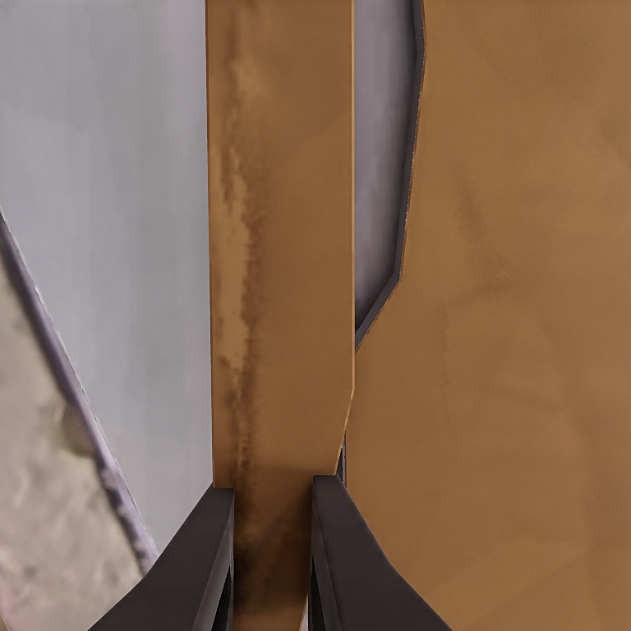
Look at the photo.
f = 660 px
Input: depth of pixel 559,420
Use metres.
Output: I'd estimate 0.158 metres.
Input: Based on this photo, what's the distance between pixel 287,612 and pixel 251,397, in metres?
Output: 0.039 metres
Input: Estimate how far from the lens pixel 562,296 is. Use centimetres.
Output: Close to 15.0 centimetres.
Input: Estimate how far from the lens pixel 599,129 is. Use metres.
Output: Its depth is about 0.141 metres.
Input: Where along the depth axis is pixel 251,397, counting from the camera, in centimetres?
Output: About 9.9 centimetres from the camera.
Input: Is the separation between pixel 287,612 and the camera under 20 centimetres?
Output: Yes.
